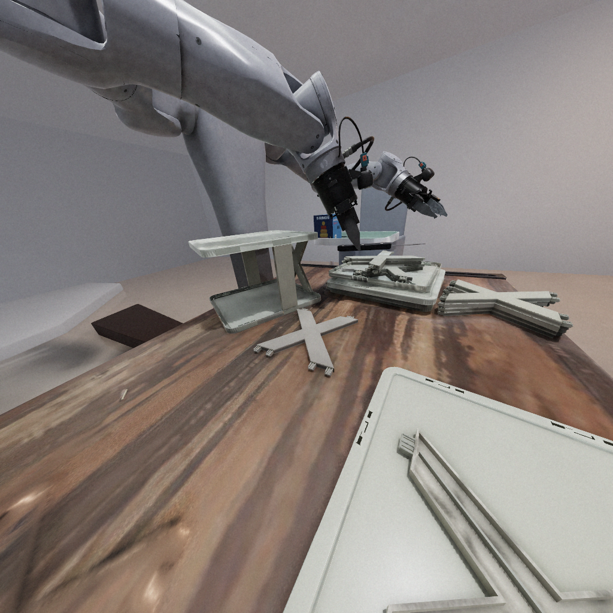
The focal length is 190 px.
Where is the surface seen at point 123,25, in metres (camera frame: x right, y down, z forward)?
(-0.180, -0.276, 0.182)

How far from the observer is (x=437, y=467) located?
0.513 feet

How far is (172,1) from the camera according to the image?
193 mm

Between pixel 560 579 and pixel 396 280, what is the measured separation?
42.0cm

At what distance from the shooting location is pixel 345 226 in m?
0.381

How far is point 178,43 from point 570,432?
0.561m

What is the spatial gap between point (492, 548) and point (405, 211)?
4.601ft

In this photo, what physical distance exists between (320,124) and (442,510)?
489 mm

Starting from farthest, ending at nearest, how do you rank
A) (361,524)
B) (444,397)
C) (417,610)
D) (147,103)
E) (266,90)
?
1. (147,103)
2. (266,90)
3. (444,397)
4. (361,524)
5. (417,610)

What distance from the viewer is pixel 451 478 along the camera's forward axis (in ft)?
0.491

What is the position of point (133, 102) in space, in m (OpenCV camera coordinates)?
(-0.302, -0.357, 0.323)

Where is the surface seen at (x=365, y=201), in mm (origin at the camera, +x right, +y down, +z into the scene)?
(414, -738, 1303)

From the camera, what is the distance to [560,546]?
0.119 meters

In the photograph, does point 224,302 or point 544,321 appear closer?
point 544,321

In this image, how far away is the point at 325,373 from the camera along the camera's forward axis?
27.0 cm

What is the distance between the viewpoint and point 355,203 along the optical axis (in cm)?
38.7

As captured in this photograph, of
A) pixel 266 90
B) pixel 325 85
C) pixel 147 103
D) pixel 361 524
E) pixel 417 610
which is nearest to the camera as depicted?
pixel 417 610

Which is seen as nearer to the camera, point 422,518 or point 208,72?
point 422,518

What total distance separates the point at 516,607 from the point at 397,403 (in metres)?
0.125

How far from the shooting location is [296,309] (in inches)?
18.29

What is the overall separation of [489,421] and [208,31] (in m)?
0.527

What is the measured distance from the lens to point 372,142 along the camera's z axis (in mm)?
359

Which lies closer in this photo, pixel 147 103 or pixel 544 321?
pixel 544 321
